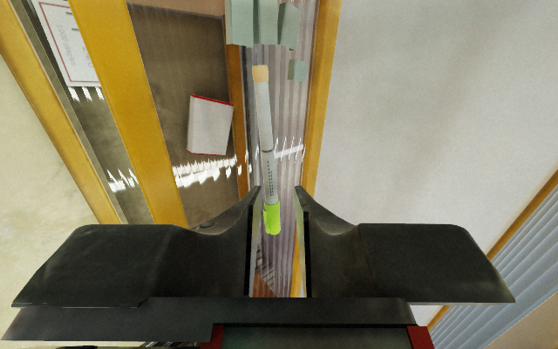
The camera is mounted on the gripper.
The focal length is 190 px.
- range to the spot at [460, 73] from gripper tips: 157 mm
- the spot at [438, 69] forward separation from fingertips along the gripper's axis: 76 mm
- fingertip plane to the spot at [459, 75]: 64 mm
